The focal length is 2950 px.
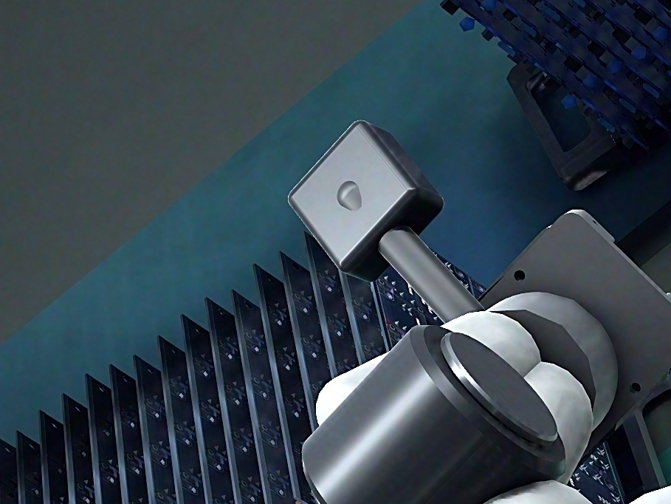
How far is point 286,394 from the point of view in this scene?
146.1cm

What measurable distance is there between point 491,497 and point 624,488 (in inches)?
26.18

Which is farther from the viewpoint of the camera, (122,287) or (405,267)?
(122,287)

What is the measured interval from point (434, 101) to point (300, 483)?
57.0cm

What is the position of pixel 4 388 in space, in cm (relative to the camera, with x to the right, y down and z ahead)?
(-22.5, 9.3, 201.4)

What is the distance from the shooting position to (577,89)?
1.69 m

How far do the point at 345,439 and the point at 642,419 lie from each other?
686 mm

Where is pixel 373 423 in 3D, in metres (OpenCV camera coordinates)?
(0.011, 0.051, 0.883)

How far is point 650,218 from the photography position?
1690 millimetres

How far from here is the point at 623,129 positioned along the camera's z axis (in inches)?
66.56

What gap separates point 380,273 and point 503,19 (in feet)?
2.13

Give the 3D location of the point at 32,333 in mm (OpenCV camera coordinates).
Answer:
(-210, 56, 2043)

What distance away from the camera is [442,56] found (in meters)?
1.96

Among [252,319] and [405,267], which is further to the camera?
[252,319]

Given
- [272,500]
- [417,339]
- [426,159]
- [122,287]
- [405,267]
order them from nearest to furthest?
[417,339], [405,267], [272,500], [426,159], [122,287]

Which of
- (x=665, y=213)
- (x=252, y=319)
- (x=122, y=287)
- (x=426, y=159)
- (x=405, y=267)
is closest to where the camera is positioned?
(x=405, y=267)

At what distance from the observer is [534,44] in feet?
5.57

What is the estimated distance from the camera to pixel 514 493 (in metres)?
0.88

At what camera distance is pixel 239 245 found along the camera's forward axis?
1951 mm

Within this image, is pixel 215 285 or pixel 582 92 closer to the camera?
pixel 582 92

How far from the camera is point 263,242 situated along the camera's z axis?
6.348 feet

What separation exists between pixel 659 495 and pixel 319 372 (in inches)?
34.37

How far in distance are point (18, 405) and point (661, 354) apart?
3.299 feet
